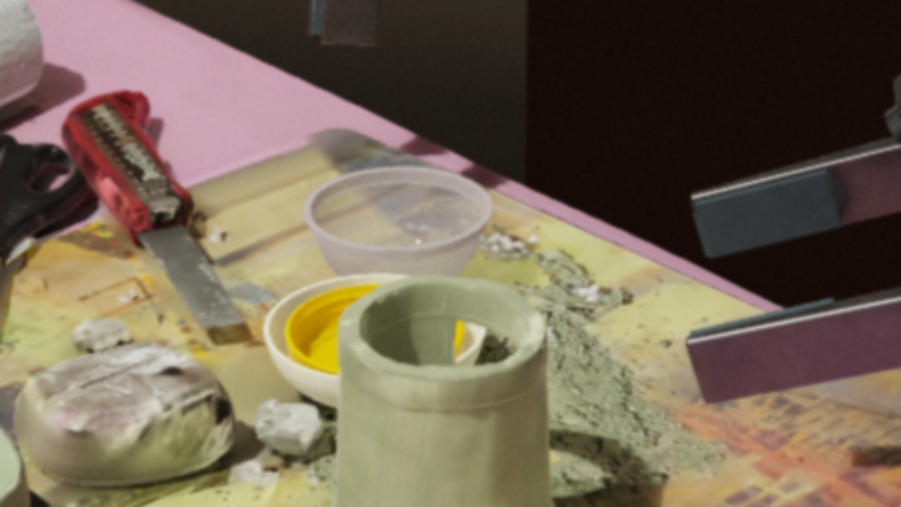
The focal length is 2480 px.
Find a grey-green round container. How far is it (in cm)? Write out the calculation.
Pixel: (429, 471)
Edges: (338, 429), (548, 429)
Apparent size = 548 - 338 = 210 px
Real size ≈ 6.9 cm
Depth = focal length × real size / apparent size = 2480 × 6.9 / 210 = 81.5 cm
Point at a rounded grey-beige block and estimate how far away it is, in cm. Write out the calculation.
Pixel: (135, 421)
Edges: (106, 349), (140, 483)
Apparent size = √((140 - 106)² + (483 - 349)²) = 138 px
Real size ≈ 5.0 cm
Depth = focal length × real size / apparent size = 2480 × 5.0 / 138 = 89.9 cm
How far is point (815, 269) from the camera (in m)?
2.302
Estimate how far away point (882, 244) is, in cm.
222.2
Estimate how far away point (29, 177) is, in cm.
107.1
